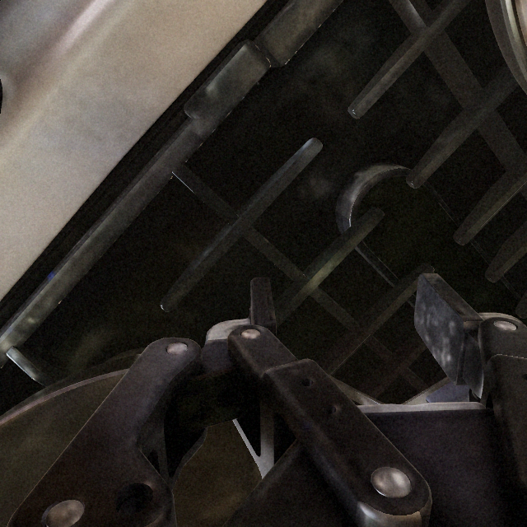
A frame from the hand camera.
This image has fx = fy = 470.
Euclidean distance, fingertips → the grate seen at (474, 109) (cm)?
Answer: About 18.1 cm.
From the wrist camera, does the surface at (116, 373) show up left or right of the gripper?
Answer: Left.
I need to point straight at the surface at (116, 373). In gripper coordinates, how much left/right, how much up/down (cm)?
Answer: Left: 9.1 cm; down: 4.4 cm.
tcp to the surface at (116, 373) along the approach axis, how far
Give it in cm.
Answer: About 1.9 cm.
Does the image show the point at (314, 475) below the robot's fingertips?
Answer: Yes.
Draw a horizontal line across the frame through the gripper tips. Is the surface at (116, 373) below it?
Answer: Yes.
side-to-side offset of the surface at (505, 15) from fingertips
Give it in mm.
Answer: Right: 84 mm.
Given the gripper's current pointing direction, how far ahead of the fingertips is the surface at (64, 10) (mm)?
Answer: About 109 mm.
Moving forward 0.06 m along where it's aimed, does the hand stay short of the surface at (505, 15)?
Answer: Yes.
